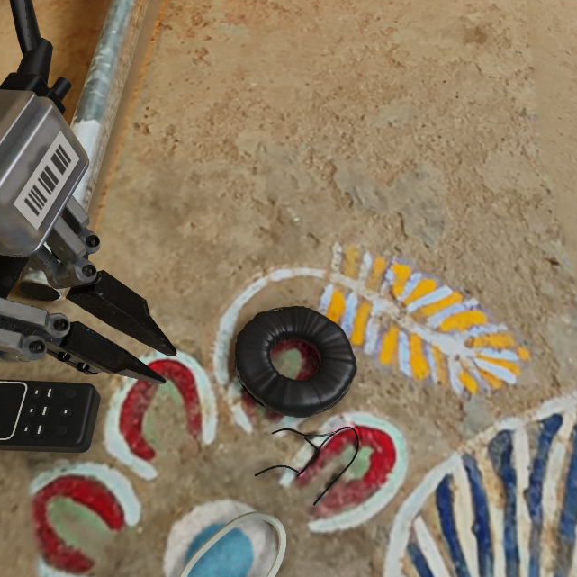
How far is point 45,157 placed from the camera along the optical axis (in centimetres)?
16.0

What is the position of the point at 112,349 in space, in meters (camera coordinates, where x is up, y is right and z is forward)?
(-0.028, -0.077, 0.245)

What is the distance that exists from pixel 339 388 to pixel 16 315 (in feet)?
0.712

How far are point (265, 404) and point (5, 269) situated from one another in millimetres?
197

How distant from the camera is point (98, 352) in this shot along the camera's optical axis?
0.787ft

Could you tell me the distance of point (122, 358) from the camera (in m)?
0.249

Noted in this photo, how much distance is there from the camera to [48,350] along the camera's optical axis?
0.239 meters

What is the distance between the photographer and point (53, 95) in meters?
0.174

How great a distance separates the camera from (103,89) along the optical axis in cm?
49.0

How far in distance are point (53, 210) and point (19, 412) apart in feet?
0.779

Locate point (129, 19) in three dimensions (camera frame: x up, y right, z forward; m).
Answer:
(0.254, -0.149, 0.539)

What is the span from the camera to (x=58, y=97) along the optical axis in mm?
177

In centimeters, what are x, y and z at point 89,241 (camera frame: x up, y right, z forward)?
(1.9, -8.4, 23.9)

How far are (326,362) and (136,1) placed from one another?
1.358ft

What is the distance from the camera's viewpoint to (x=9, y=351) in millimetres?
212

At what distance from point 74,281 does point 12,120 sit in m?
0.098

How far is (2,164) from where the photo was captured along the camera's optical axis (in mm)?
150
